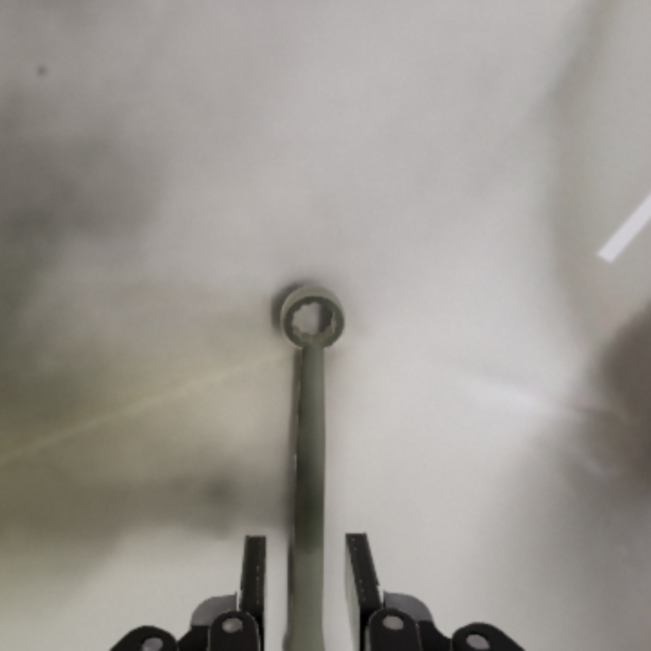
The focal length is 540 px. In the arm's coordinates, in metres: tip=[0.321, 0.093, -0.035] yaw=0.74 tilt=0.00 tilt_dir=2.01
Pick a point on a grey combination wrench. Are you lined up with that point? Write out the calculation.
Grey combination wrench: at (313, 467)
Going straight down, the gripper lands at: (304, 528)
Error right in the picture ≈ 0.004 m
Error up in the picture ≈ 0.024 m
Picture right, in the arm's axes = (cos(yaw), sin(yaw)) = (cos(0.74), sin(0.74)) = (0.738, 0.674)
Picture up, in the arm's axes = (-sin(yaw), cos(yaw)) = (-0.674, 0.738)
Move = error right · picture right + error up · picture up = 0.004 · (0.738, 0.674) + 0.024 · (-0.674, 0.738) = (-0.013, 0.020) m
New position = tip + move = (0.321, 0.093) + (-0.013, 0.020) = (0.308, 0.113) m
Distance to move = √((-0.013)² + 0.020²) = 0.024 m
Lined up (within 0.02 m)? 0.024 ≥ 0.02, so no
